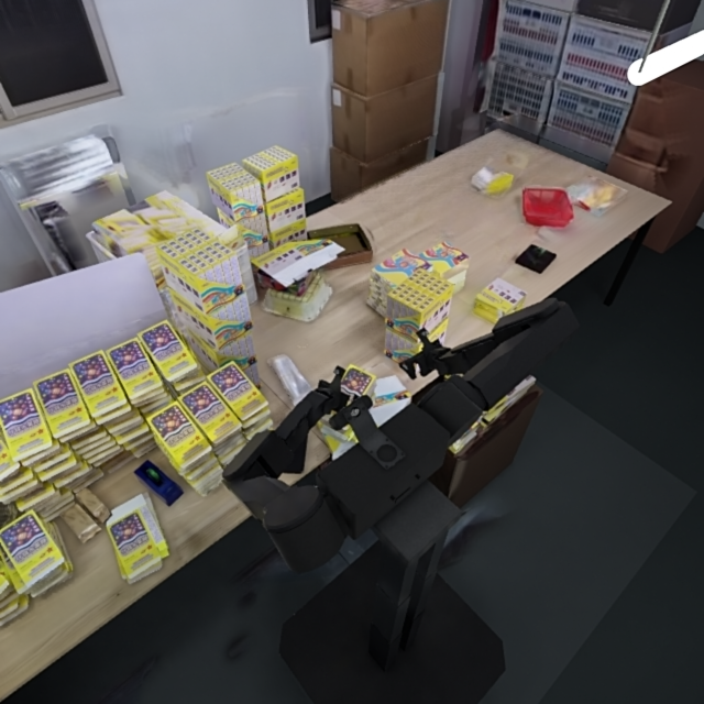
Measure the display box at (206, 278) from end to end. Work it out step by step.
Physical size ≈ 25.8 cm
Opposite edges: (183, 232), (220, 307)
Size in pixels = √((220 − 183)² + (307 − 232)²) = 84 px
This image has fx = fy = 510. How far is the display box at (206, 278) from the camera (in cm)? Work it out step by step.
Depth = focal length × physical size / size in pixels = 510 × 25.8 / 84 = 156.6 cm
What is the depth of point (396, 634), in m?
1.439
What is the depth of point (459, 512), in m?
1.045
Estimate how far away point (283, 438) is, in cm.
134.1
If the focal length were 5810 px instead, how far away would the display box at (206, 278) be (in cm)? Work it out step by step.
Depth = focal length × physical size / size in pixels = 5810 × 25.8 / 84 = 1784.5 cm
